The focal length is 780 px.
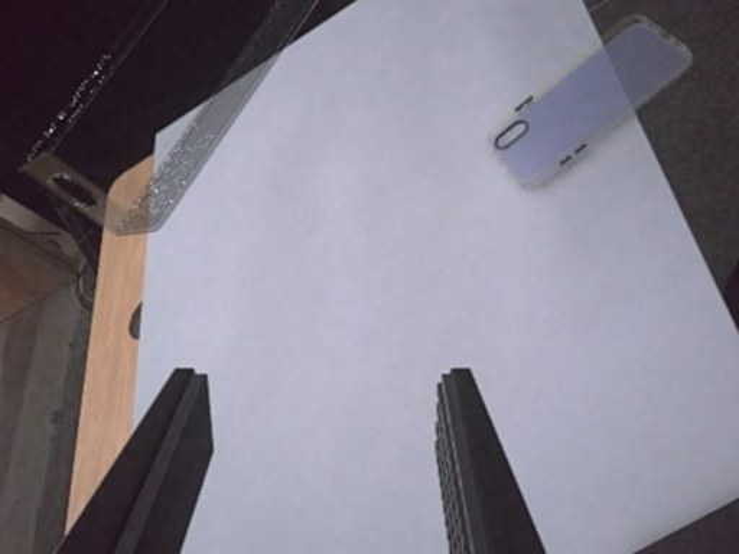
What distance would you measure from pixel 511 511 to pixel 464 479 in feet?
0.038

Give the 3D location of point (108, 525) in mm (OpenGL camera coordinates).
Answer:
(-40, -39, -121)

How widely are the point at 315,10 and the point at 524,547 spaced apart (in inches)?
77.20

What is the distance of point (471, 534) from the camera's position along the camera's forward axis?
0.121 meters

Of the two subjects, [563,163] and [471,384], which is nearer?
[471,384]

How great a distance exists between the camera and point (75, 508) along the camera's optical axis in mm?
740

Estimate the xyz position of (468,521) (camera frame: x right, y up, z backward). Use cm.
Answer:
(1.6, -3.9, -12.4)

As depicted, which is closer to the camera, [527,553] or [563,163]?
[527,553]

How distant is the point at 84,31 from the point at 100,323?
125.0cm

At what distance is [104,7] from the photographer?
1836 mm

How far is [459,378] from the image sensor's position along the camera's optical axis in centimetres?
16.5

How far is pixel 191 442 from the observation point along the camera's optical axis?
0.505ft

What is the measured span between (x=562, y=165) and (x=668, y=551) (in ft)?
0.902

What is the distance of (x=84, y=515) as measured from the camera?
0.405 ft

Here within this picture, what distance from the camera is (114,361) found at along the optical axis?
81.6cm

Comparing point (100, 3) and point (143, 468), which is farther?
point (100, 3)

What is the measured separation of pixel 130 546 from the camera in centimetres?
11.8
